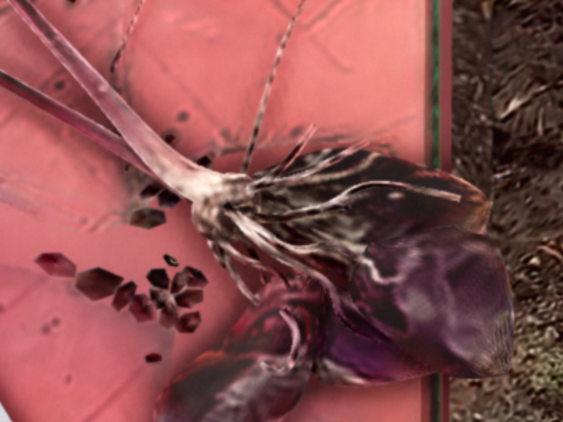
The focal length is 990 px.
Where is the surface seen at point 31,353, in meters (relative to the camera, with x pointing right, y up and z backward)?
(-0.084, -0.048, -0.328)

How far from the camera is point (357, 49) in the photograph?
33.9 cm

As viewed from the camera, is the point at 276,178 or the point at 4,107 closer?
the point at 276,178

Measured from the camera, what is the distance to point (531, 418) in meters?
1.028

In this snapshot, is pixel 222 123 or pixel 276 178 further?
pixel 222 123

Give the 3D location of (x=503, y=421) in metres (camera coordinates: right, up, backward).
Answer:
(0.228, -0.216, -1.032)

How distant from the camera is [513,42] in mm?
1084

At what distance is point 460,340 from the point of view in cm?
31.6

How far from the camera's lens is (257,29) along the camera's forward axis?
1.110 feet

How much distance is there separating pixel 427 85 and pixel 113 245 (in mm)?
120

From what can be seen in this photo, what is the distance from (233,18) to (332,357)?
0.392ft

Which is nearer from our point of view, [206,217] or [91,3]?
[206,217]

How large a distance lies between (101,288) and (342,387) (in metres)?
0.087

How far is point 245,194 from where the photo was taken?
0.311 metres

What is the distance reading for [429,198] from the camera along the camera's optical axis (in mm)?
329

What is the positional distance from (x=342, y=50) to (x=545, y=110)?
783 millimetres

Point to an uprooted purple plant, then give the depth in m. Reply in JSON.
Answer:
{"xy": [356, 230], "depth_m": 0.326}

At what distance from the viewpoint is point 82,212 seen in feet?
1.089
